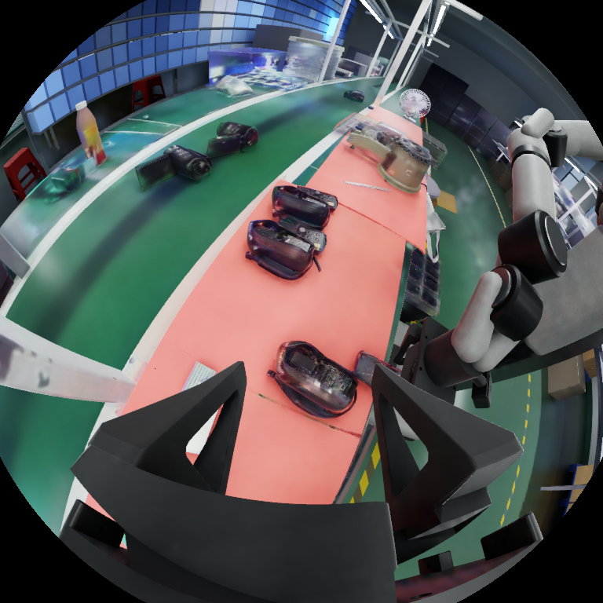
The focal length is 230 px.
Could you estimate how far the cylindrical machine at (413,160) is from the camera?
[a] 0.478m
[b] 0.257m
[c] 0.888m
a
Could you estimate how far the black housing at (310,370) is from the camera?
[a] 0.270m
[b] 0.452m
a
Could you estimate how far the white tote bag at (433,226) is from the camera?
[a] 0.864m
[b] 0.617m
a
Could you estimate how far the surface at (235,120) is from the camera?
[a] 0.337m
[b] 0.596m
b
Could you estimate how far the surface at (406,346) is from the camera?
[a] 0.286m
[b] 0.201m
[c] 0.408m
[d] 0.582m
a
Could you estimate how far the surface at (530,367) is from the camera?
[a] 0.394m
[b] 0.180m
a
